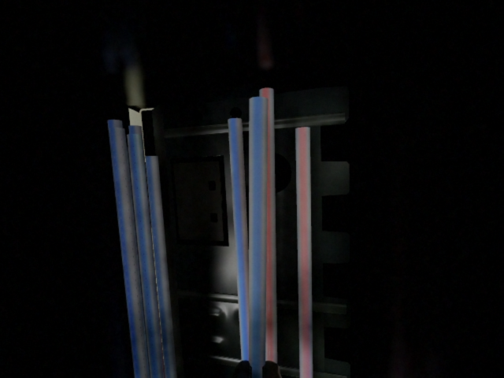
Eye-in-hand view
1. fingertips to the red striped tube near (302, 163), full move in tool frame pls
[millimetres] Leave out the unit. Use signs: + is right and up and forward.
(17, 70, 28)
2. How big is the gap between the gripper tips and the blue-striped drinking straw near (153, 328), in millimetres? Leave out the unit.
55
